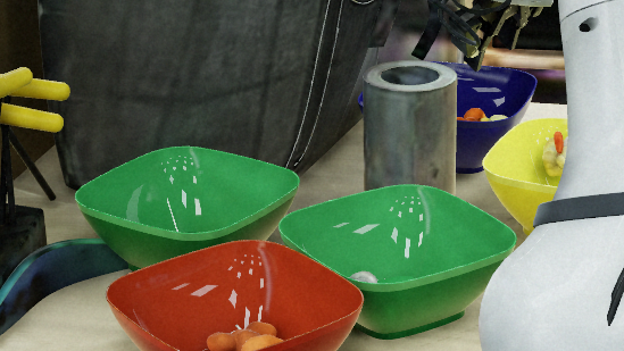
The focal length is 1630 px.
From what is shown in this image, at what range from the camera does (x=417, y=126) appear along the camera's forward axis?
5.742 ft

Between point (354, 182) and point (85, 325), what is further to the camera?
point (354, 182)

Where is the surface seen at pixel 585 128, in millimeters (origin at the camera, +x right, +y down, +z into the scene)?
(169, -29, 1003)

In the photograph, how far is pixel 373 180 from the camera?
5.894 feet

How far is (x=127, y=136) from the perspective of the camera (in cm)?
183.8

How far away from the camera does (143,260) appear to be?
1652 millimetres

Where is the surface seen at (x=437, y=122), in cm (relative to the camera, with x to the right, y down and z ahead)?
(13.5, -5.8, 175.6)

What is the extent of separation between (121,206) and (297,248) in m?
0.268

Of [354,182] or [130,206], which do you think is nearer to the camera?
[130,206]

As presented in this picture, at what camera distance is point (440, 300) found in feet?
4.985

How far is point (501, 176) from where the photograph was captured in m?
1.697

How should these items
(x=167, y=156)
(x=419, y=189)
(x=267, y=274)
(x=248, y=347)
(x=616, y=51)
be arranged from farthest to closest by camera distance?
(x=167, y=156) > (x=419, y=189) > (x=267, y=274) > (x=248, y=347) > (x=616, y=51)

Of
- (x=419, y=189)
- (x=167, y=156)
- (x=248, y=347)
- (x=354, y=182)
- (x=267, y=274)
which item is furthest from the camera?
(x=354, y=182)

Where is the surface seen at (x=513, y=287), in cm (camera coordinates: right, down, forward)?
(12.0, 6.7, 96.8)

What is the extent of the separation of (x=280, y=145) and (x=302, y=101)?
61 mm

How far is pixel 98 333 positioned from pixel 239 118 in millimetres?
346

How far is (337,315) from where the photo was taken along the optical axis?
148.4cm

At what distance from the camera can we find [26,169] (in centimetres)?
195.9

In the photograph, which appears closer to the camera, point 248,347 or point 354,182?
point 248,347

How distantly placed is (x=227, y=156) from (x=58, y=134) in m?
0.214

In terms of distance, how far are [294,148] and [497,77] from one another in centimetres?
31.6

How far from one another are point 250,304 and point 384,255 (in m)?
0.178

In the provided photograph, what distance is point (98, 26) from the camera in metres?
1.785
